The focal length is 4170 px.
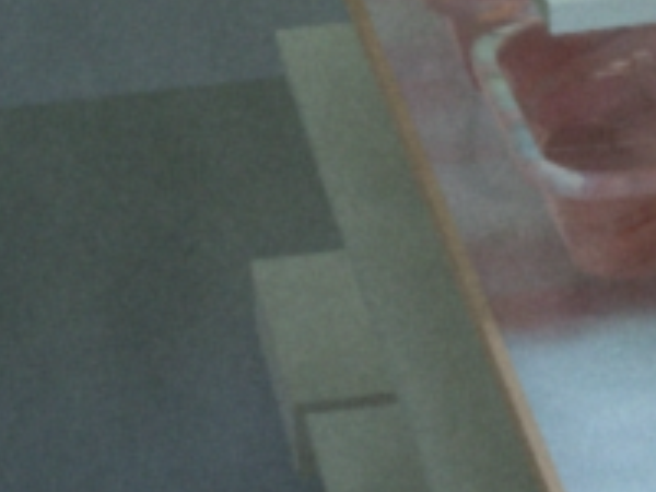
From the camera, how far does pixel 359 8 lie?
3.574m

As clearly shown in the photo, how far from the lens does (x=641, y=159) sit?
320.6cm

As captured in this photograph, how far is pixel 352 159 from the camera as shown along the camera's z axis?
13.534 feet

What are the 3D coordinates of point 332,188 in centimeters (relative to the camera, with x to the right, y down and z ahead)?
(0.5, -5.6, 406.2)

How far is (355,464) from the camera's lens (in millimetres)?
4531

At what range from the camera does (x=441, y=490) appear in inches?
136.65

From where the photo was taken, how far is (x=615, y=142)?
3.239 metres

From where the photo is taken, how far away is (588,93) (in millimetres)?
3255

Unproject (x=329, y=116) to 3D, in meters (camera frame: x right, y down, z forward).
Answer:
(0.002, -0.131, 4.230)

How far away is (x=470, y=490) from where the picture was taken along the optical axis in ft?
11.375

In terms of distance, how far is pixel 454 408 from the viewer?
3608mm

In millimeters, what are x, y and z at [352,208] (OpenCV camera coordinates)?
(24, -36, 4015)
